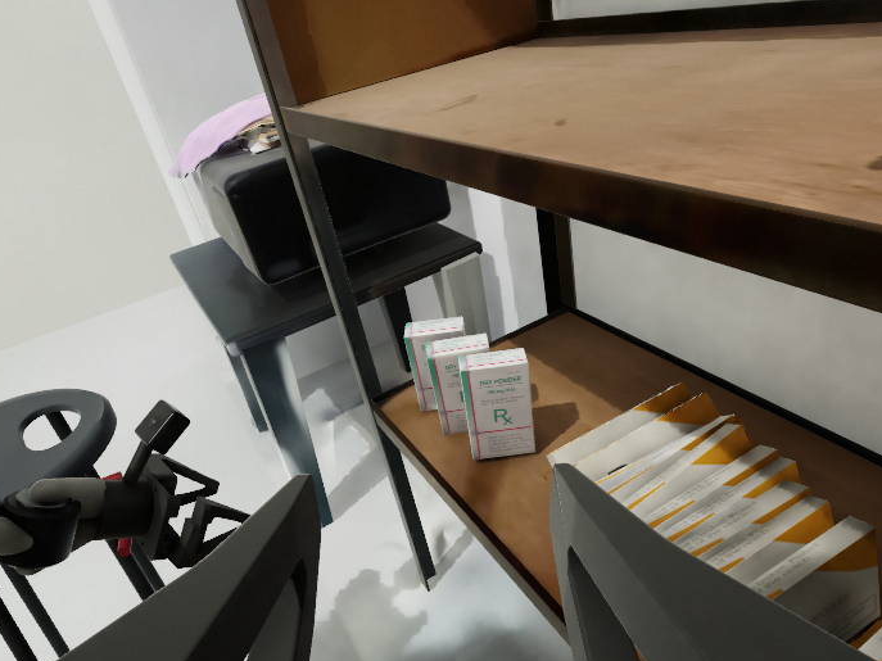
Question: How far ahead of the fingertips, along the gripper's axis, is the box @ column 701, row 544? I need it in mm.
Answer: About 219 mm

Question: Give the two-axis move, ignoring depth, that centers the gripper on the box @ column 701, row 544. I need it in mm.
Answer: 192 mm to the right, 250 mm down

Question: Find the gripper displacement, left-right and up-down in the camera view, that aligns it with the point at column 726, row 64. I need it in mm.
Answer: 198 mm to the right, 41 mm up

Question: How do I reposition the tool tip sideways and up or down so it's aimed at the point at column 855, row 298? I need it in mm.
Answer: 123 mm to the right, 4 mm up

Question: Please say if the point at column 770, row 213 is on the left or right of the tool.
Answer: Right

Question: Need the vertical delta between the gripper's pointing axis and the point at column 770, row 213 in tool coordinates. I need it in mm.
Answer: 21 mm up

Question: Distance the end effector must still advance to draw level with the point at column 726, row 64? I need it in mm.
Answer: About 355 mm

